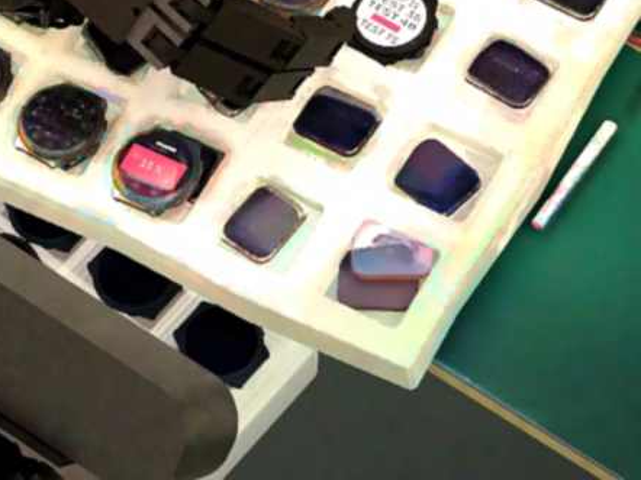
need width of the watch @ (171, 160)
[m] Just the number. 0.06
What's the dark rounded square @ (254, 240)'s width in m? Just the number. 0.04
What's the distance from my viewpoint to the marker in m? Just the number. 2.04
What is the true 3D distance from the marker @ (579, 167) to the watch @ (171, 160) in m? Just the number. 0.25
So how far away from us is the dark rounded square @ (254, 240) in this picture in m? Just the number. 2.02
